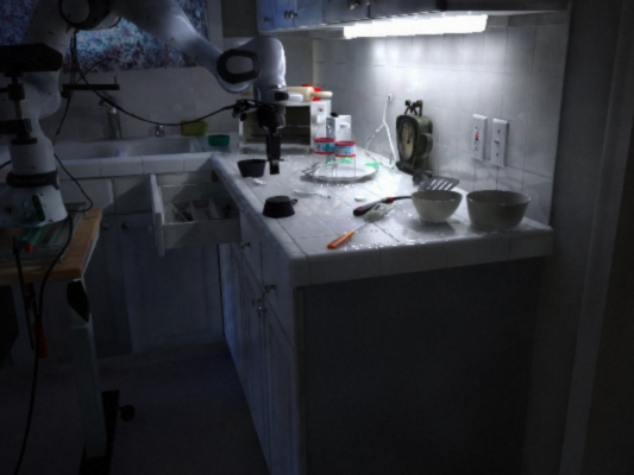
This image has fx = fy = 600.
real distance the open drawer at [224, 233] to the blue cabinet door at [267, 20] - 1.1 metres
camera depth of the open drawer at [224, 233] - 1.9 metres
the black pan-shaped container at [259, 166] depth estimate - 2.0 metres
